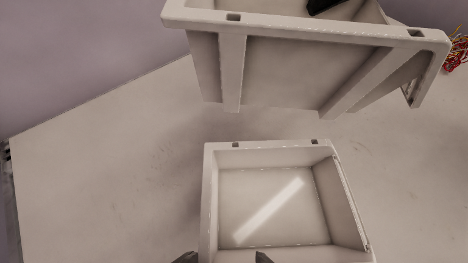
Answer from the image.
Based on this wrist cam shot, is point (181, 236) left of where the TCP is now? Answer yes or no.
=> Yes
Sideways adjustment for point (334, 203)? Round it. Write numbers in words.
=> Thirteen centimetres right
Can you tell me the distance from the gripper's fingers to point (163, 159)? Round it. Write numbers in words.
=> Twenty-six centimetres
